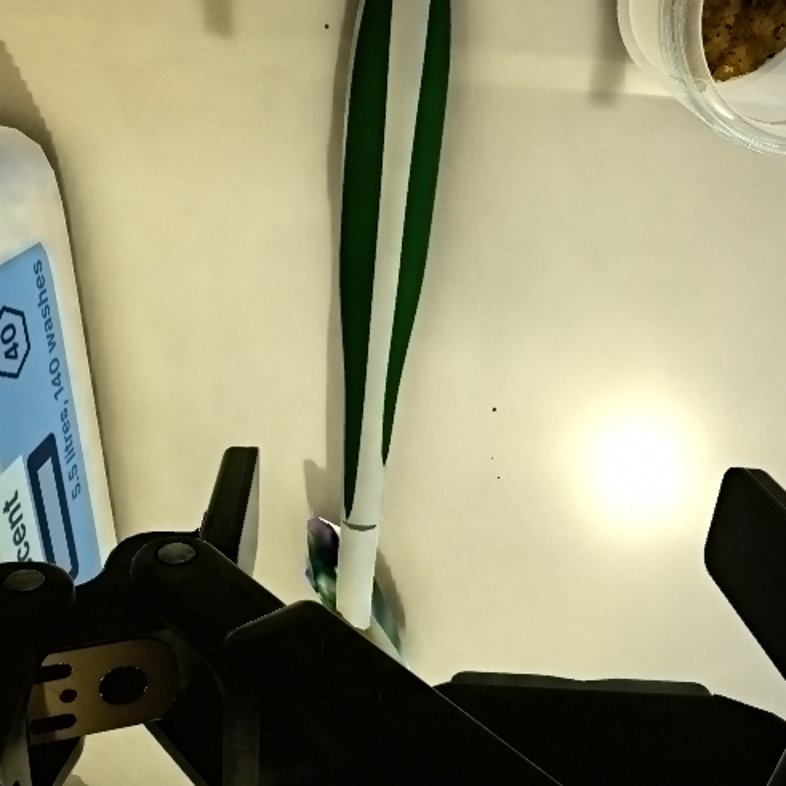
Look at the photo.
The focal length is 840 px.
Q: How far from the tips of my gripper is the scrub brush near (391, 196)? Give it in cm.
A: 8.2 centimetres.
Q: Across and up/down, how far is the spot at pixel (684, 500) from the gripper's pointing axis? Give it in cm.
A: 8.5 centimetres right, 5.6 centimetres down.
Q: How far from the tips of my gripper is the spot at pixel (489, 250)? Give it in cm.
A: 10.2 centimetres.
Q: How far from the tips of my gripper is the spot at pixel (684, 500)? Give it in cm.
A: 13.6 centimetres.
